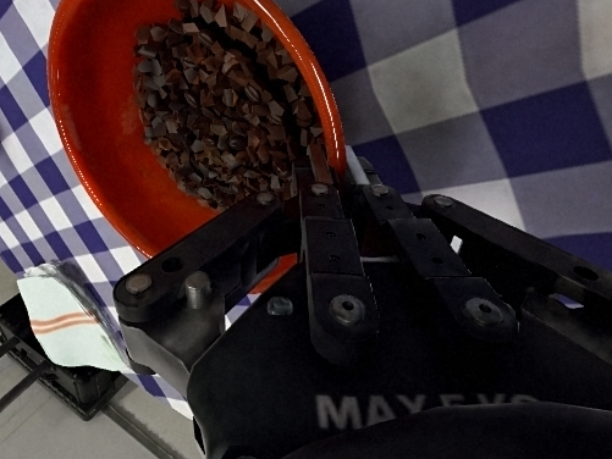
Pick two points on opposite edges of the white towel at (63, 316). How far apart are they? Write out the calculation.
True span: about 17.9 cm
Opposite edges: (31, 267), (98, 367)
Apparent span = sqrt((98 - 31)^2 + (367 - 267)^2) = 120 px
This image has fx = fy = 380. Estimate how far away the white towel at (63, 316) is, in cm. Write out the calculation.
Distance from the camera = focal length * true span / apparent span = 380 * 17.9 / 120 = 56.7 cm
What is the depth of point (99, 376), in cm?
117.8
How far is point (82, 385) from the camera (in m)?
1.130
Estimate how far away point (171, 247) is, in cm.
9.7
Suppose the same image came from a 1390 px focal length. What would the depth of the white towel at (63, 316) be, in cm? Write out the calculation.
Distance from the camera = focal length * true span / apparent span = 1390 * 17.9 / 120 = 207.3 cm
